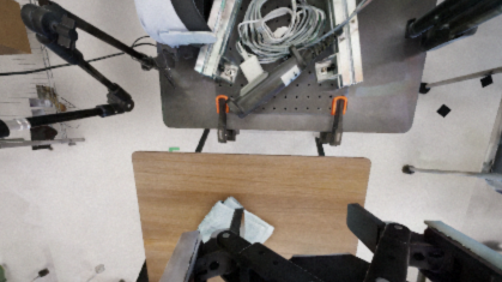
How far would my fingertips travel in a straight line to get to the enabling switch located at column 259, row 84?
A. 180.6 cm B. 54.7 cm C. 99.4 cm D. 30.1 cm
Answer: D
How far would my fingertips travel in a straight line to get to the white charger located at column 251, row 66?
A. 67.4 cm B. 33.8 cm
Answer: B
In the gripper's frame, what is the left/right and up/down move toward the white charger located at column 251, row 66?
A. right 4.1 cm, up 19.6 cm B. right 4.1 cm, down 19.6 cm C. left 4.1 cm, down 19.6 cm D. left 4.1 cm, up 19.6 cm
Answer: D
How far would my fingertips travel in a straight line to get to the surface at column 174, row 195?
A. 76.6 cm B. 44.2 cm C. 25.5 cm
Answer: B
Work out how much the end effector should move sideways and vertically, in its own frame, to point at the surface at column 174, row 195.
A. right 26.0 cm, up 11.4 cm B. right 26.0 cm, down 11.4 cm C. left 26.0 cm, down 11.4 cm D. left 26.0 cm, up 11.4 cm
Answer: C
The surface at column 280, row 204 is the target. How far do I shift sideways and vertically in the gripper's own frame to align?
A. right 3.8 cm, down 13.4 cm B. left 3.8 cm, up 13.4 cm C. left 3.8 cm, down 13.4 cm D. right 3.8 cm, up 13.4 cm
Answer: A
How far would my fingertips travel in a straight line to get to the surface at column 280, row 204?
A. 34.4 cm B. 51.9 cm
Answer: A
